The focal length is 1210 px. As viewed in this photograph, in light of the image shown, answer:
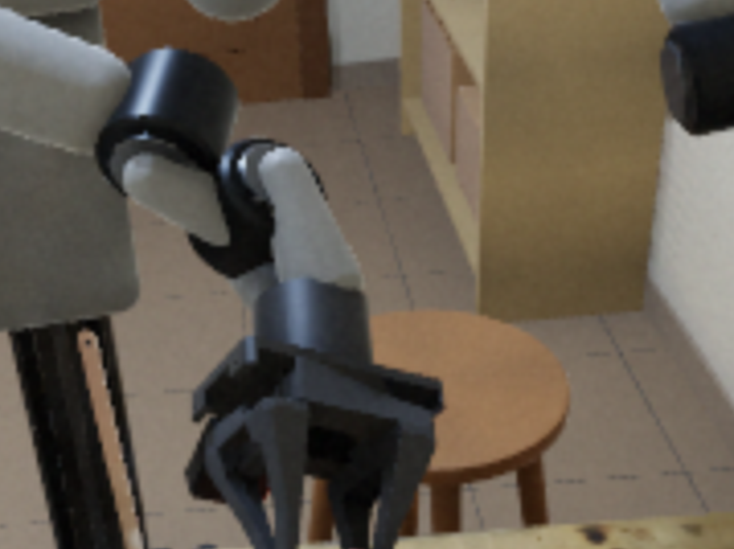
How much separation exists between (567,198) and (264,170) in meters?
1.727

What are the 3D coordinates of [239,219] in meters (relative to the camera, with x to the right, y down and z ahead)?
(-0.061, -0.027, 0.580)

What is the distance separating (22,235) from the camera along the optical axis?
0.960 metres

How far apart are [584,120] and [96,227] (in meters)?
1.363

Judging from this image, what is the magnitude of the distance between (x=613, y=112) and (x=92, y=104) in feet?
5.598

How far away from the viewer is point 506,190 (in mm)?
2236

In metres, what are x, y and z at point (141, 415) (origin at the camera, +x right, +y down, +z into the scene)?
(-0.406, 0.256, 2.149)

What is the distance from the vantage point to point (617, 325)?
2371mm

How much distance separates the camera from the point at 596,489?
6.503 feet

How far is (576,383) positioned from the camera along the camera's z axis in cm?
222.1

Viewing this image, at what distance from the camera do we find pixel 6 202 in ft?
3.091

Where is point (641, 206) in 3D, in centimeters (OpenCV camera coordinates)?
(47.4, -11.8, 229.3)

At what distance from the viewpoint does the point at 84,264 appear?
98.7 centimetres

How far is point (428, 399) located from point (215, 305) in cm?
192.0

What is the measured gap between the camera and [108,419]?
49.2cm

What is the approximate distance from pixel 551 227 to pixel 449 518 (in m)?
0.982

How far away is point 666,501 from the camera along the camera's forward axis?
1.959 m
